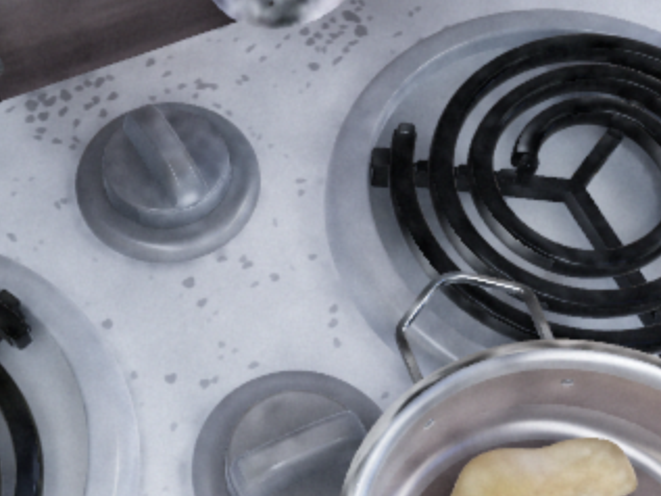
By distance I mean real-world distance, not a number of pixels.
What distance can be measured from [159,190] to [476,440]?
4.26 inches

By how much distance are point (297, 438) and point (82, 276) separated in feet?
0.273

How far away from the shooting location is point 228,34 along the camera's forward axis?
0.300 m

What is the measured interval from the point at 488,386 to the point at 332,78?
11.9cm

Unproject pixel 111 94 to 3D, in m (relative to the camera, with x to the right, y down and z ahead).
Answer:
(-0.068, -0.047, 0.285)

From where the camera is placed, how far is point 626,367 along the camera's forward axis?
0.213 m

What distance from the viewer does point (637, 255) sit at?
0.812ft

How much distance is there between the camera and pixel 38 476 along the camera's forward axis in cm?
20.5

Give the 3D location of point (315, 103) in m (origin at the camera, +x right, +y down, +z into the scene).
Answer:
(-0.005, -0.043, 0.289)

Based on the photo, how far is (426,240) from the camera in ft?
0.804

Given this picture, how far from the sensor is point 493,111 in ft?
0.879

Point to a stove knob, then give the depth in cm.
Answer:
(165, 182), 25.1 cm

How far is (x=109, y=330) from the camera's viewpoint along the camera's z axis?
9.65 inches

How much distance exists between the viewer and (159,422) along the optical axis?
23.3cm
